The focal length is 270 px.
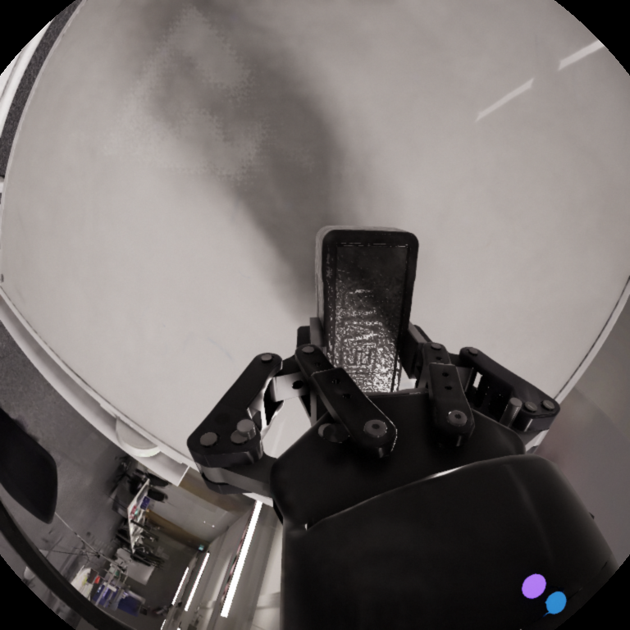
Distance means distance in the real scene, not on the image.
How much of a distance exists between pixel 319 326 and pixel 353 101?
0.174 m

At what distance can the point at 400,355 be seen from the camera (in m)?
0.148

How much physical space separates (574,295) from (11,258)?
0.790 m

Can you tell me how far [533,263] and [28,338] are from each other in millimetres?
737

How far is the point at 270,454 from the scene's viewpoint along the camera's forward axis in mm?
292

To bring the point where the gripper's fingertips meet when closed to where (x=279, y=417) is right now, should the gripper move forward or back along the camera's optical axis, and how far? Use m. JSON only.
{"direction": "forward", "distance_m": 0.101}

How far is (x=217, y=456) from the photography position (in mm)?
67

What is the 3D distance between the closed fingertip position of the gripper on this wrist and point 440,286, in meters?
0.092

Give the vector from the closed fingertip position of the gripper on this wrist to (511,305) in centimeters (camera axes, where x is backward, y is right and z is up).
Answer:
(-3.5, 15.2, 1.8)

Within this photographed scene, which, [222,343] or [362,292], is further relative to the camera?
[222,343]

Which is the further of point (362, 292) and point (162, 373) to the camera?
point (162, 373)

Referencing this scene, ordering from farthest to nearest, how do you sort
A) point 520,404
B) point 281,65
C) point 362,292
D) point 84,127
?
point 84,127, point 281,65, point 362,292, point 520,404

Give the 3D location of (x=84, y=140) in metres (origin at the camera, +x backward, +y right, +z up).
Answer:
(-0.184, -0.262, 0.198)

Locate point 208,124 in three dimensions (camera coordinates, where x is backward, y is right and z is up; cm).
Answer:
(-17.9, -9.0, 16.1)

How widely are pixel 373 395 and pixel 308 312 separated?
0.455 ft

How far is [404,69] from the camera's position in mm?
148

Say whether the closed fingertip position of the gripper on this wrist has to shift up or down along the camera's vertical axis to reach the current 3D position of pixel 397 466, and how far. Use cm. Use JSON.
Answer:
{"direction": "down", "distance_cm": 3.2}

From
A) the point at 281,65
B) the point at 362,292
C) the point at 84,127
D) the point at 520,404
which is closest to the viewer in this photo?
the point at 520,404

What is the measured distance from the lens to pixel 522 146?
0.154 metres

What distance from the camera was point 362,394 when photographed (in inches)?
3.30

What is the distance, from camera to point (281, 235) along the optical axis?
20.7cm

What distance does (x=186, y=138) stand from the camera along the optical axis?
7.23 inches

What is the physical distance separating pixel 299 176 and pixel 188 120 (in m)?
0.118

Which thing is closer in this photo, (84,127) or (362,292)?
(362,292)

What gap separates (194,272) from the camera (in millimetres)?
225

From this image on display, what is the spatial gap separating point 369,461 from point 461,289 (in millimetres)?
186

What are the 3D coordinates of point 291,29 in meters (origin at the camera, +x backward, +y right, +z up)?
(-0.141, -0.020, 0.244)
